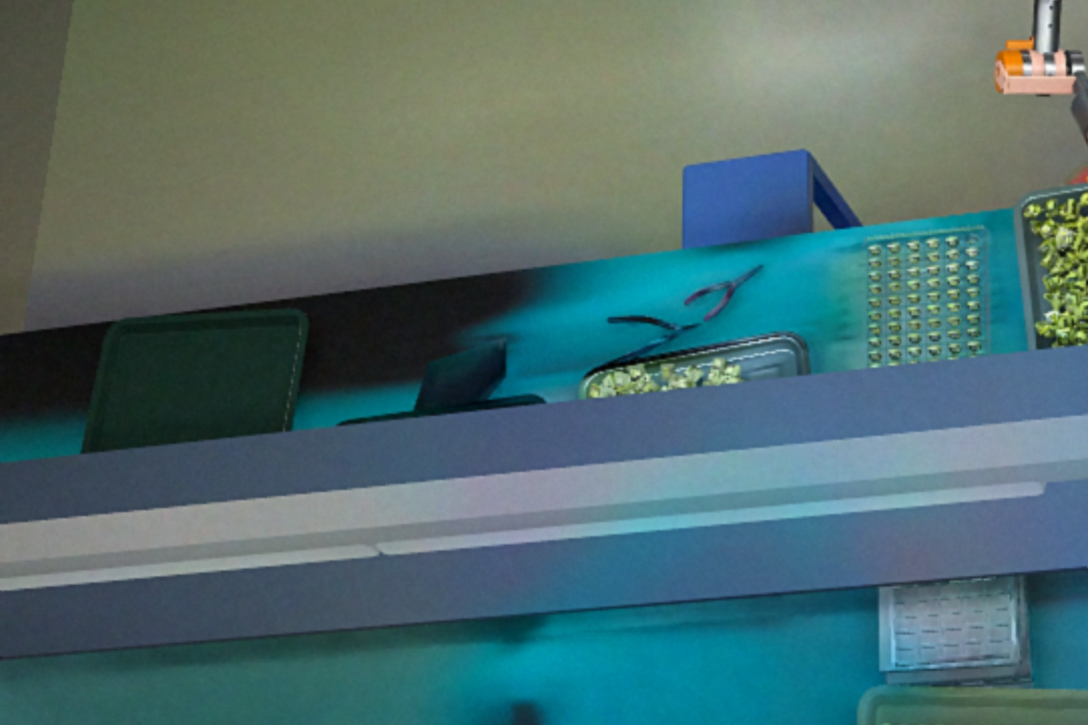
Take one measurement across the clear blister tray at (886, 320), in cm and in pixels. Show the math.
Physical size ≈ 20.1 cm
Edge pixels: (861, 299), (991, 294)
Apparent size = sqrt((991 - 861)^2 + (299 - 294)^2) = 130 px
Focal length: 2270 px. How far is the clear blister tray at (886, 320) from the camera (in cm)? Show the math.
Depth = focal length * physical size / apparent size = 2270 * 20.1 / 130 = 351.0 cm
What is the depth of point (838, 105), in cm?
459.0
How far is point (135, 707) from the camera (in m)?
3.631
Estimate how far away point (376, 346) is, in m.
3.787
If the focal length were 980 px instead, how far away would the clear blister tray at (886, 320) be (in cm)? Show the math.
Depth = focal length * physical size / apparent size = 980 * 20.1 / 130 = 151.5 cm
